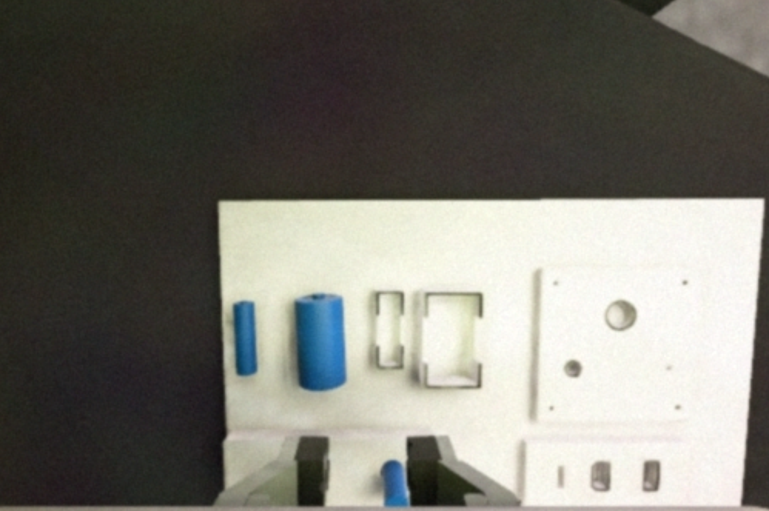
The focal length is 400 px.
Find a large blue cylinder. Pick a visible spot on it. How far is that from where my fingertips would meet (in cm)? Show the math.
Where the fingertips would meet: at (367, 452), depth ≈ 14.1 cm
Large blue cylinder: at (324, 364), depth ≈ 25.3 cm
Ahead = object depth − fingertip depth = 25.3 − 14.1 = 11.2 cm
Right of the fingertips ≈ -2.8 cm
Down from the fingertips ≈ -0.2 cm
Distance = √(ahead² + right² + down²) = √(11.2² + (-2.8)² + (-0.2)²) = 11.5 cm
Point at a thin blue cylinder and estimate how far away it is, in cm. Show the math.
Pixel: (245, 344)
Edge pixels: (243, 300), (247, 375)
Apparent span = √((247 − 243)² + (375 − 300)²) = 75 px
Real span ≈ 5.2 cm
Depth = focal length × real span / apparent span = 400 × 5.2 / 75 = 27.7 cm
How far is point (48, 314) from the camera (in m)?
0.29
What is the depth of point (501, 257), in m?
0.28
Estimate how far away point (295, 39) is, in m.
0.27
